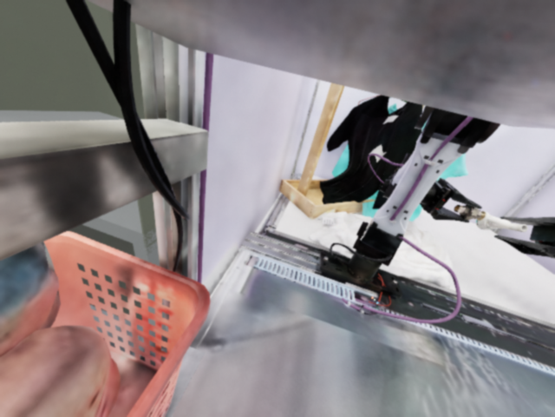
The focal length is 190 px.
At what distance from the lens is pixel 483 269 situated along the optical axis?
672mm

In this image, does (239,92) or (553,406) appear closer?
(239,92)

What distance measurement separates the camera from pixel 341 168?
1.049 meters

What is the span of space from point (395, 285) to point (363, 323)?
151 millimetres

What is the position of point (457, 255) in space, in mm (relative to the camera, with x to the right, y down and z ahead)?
(685, 180, 717)

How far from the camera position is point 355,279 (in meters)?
0.451

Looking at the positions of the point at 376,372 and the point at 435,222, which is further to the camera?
the point at 435,222

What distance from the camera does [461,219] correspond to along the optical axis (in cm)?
51.6

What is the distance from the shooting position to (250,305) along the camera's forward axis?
14.05 inches

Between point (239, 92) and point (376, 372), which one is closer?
point (239, 92)

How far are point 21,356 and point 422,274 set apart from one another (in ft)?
2.310

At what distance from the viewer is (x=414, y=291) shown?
1.609 ft

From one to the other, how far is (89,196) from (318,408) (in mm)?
352

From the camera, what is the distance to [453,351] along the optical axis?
37.1 centimetres

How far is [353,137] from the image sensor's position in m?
0.961

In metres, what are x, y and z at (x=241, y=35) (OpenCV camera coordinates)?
(-0.011, -0.054, 0.059)

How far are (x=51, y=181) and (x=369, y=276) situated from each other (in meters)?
0.509

